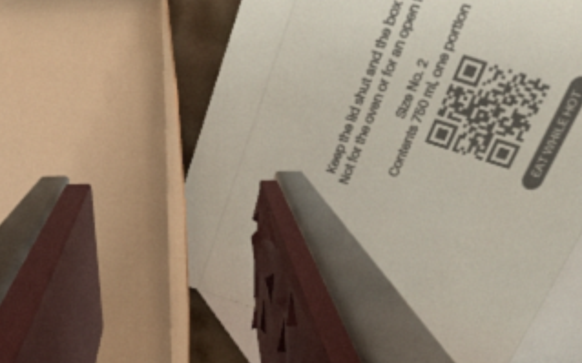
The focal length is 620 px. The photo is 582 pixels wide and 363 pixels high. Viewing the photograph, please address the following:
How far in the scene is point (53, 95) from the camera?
186mm

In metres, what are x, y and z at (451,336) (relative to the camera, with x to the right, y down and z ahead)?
(0.053, 0.053, 0.218)

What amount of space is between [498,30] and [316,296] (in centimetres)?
16.6

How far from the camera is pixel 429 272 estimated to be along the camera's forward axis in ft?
0.696

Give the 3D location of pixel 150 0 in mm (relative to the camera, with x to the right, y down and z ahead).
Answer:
(-41, -53, 182)

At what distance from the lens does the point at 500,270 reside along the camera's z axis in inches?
8.40

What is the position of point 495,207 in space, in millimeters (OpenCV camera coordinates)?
(62, 9, 208)

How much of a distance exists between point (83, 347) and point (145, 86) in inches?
5.29

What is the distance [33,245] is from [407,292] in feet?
0.567

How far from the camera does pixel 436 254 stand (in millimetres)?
211

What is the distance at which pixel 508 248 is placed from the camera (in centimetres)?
21.2

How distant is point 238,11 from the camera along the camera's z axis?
0.190 metres

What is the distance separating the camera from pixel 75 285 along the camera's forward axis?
0.061m

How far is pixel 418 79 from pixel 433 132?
17 millimetres

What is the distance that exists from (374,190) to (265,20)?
6.3 cm

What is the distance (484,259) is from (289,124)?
7.7cm

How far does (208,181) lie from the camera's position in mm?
201

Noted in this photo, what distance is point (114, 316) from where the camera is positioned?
0.206 m
